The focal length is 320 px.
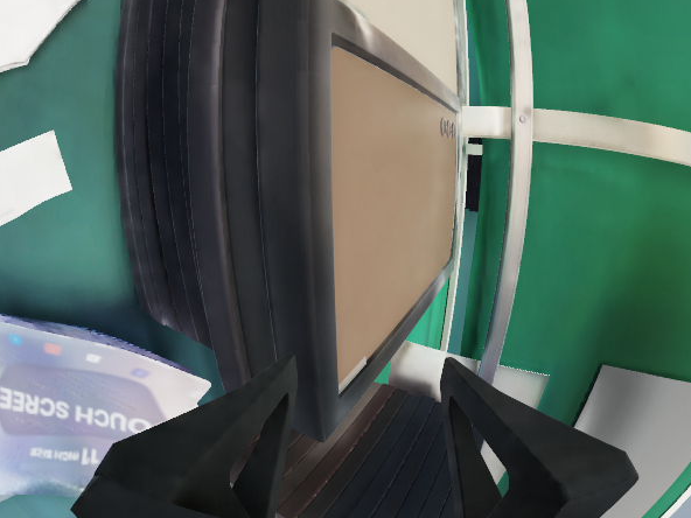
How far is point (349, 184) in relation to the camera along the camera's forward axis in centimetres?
14.2

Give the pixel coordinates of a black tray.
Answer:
(306, 27)

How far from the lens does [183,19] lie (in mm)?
131

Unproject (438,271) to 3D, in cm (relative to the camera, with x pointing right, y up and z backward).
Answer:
(9.6, -1.3, -32.6)

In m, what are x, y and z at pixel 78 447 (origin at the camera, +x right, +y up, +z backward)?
(-0.251, -0.176, -0.194)

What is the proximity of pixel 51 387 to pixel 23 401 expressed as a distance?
32 mm

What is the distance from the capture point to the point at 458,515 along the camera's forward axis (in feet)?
0.246

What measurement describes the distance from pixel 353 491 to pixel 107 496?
388 millimetres

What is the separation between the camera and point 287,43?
0.098 metres

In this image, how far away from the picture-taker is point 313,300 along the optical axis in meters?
0.126

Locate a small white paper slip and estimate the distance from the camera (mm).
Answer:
(21, 167), 155 mm

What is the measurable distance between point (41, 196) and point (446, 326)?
1.383 meters

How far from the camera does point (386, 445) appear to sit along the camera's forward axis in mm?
404

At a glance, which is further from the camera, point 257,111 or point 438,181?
point 438,181

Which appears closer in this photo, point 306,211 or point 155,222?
point 306,211

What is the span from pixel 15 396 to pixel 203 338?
0.186 m

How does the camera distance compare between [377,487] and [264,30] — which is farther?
[377,487]

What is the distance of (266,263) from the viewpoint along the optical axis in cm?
13.2

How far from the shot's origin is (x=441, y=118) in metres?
0.265
